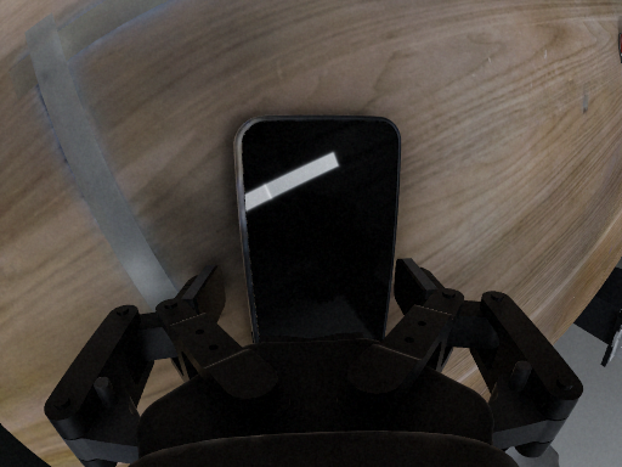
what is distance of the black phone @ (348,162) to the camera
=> As far as I can tell, the black phone @ (348,162) is 13.7 cm from the camera.
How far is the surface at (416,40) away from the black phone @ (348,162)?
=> The actual distance between the surface at (416,40) and the black phone @ (348,162) is close to 8.7 cm.
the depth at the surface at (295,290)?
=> The picture puts the surface at (295,290) at a depth of 14.9 cm.
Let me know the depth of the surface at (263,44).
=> Looking through the camera, the surface at (263,44) is about 12.3 cm away.
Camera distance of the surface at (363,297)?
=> From where the picture was taken, the surface at (363,297) is about 16.4 cm away.
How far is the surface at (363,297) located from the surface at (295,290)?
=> In the real scene, the surface at (363,297) and the surface at (295,290) are separated by 4.0 cm, point to point.
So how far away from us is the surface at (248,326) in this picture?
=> The camera sees the surface at (248,326) at a depth of 16.3 cm.
